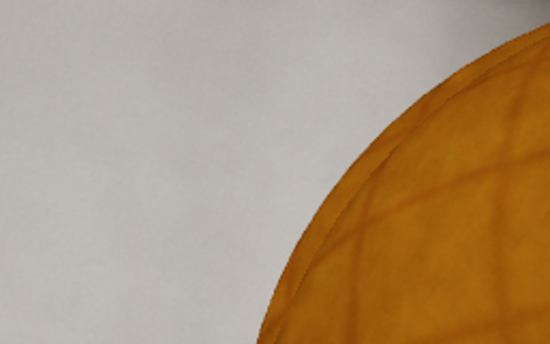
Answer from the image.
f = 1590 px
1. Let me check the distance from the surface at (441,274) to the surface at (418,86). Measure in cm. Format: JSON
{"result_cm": 20.6}
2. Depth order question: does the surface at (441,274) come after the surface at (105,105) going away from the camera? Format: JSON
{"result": false}
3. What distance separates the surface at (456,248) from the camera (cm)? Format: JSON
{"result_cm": 12.9}
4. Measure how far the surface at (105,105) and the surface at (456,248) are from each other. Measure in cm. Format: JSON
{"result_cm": 21.5}
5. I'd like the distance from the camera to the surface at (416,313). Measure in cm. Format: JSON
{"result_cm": 12.9}
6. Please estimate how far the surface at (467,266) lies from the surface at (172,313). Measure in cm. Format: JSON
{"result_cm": 21.5}
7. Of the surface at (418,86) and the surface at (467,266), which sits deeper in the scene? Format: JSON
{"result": "surface at (418,86)"}
